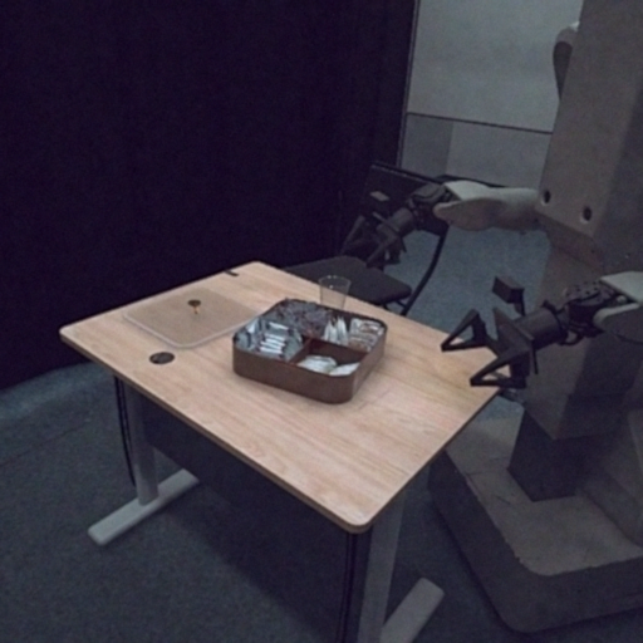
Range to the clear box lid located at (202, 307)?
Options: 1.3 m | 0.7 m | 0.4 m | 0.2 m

1.3 m

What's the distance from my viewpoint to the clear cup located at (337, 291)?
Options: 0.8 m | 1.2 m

1.2 m

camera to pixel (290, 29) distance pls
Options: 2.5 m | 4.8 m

2.5 m

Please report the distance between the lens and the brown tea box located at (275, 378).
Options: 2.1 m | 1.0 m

1.0 m

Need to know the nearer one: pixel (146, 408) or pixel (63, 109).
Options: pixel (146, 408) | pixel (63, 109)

pixel (146, 408)

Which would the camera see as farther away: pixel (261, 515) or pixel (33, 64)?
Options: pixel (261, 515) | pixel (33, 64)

pixel (33, 64)

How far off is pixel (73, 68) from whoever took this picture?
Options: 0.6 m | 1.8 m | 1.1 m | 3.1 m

1.8 m

